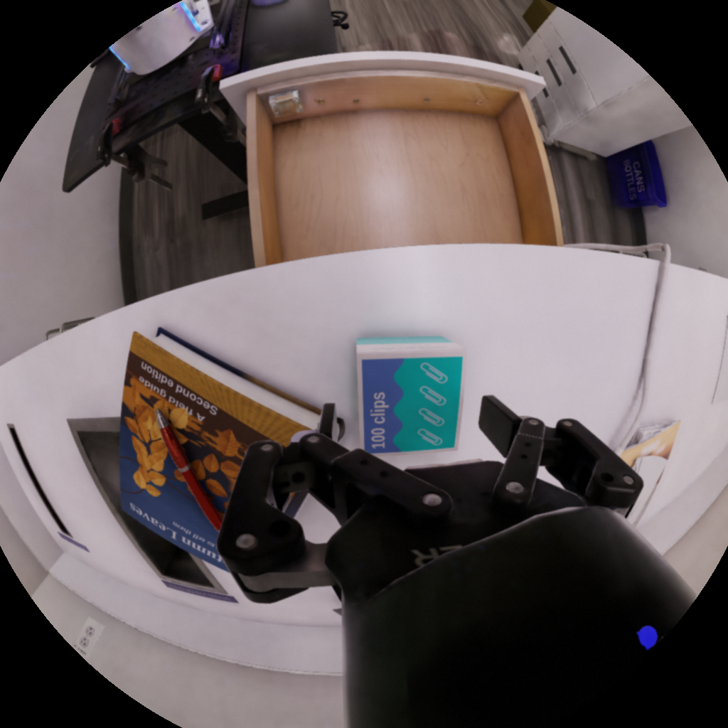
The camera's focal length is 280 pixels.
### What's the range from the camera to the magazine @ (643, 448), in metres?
0.249 metres

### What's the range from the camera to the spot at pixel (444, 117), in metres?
0.299 metres

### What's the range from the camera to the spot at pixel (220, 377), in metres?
0.205 metres

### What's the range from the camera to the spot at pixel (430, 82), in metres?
0.227 metres

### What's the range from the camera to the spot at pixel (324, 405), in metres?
0.147 metres

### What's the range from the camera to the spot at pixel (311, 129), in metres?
0.302 metres

